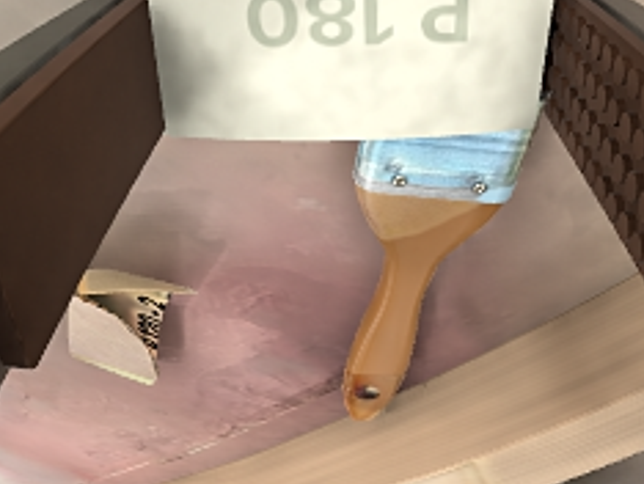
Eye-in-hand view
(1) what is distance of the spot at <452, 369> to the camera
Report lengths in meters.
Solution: About 0.240 meters from the camera.
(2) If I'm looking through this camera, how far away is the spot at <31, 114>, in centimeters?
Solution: 5.4 centimeters.
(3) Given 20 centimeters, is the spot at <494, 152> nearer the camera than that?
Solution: yes
